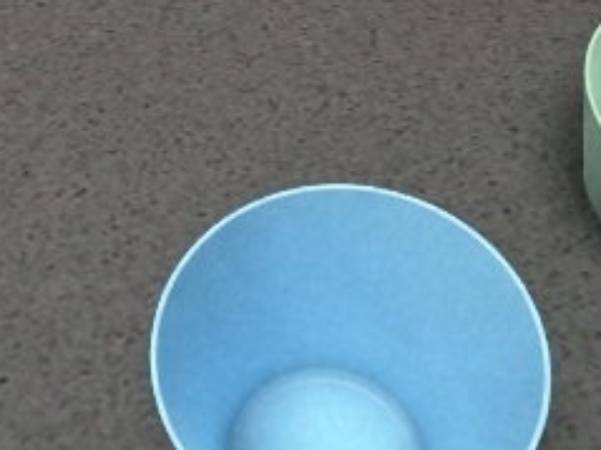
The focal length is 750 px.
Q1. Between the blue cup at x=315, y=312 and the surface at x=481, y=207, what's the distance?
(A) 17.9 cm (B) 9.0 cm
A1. (B) 9.0 cm

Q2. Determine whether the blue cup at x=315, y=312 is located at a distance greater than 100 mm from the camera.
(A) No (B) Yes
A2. (B) Yes

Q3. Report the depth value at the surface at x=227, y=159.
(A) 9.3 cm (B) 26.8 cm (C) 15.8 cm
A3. (B) 26.8 cm

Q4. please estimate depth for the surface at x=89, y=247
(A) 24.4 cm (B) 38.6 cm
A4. (A) 24.4 cm

